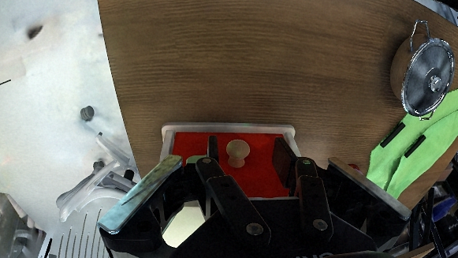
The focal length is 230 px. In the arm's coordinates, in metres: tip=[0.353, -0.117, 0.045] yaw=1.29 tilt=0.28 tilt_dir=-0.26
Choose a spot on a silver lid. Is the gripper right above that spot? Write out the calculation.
Silver lid: pixel (422, 84)
Where the gripper would land: (236, 100)
Error right in the image ≈ 0.200 m
Error up in the image ≈ 0.063 m
Image right, in the arm's axes = (cos(yaw), sin(yaw)) = (cos(1.29), sin(1.29)) = (0.277, 0.961)
Image up, in the arm's axes = (-sin(yaw), cos(yaw)) = (-0.961, 0.277)
Move = error right * image right + error up * image up = 0.200 * (0.277, 0.961) + 0.063 * (-0.961, 0.277) = (-0.005, 0.210) m
Target = tip + move = (0.353, -0.117) + (-0.005, 0.210) = (0.348, 0.093) m
Distance to move = sqrt((-0.005)^2 + 0.210^2) = 0.210 m
Lined up (within 0.02 m)? 0.210 >= 0.02, so no
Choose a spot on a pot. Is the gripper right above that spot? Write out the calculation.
Pot: pixel (418, 39)
Where the gripper would land: (236, 100)
Error right in the image ≈ 0.190 m
Error up in the image ≈ 0.107 m
Image right, in the arm's axes = (cos(yaw), sin(yaw)) = (cos(1.29), sin(1.29)) = (0.277, 0.961)
Image up, in the arm's axes = (-sin(yaw), cos(yaw)) = (-0.961, 0.277)
Move = error right * image right + error up * image up = 0.190 * (0.277, 0.961) + 0.107 * (-0.961, 0.277) = (-0.050, 0.212) m
Target = tip + move = (0.353, -0.117) + (-0.050, 0.212) = (0.303, 0.095) m
Distance to move = sqrt((-0.050)^2 + 0.212^2) = 0.218 m
Lined up (within 0.02 m)? 0.218 >= 0.02, so no
